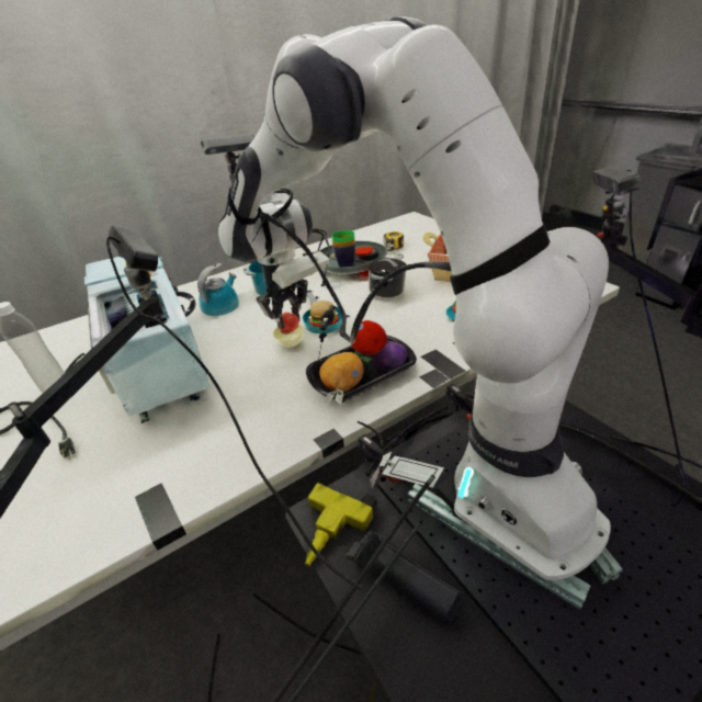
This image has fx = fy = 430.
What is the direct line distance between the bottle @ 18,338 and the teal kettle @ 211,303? Roughly 0.467 m.
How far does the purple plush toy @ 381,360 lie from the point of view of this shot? Roughly 0.984 m.
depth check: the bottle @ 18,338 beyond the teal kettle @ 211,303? No.
